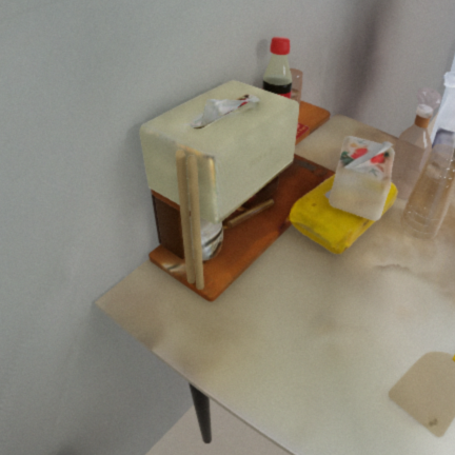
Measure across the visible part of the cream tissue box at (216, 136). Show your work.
True size ≈ 15.8 cm
Opposite edges: (187, 101), (260, 189)
Size in the image = √((260 - 187)² + (189 - 101)²) = 114 px
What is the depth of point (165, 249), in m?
0.66
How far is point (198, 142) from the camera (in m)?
0.46
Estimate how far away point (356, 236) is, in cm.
66.8
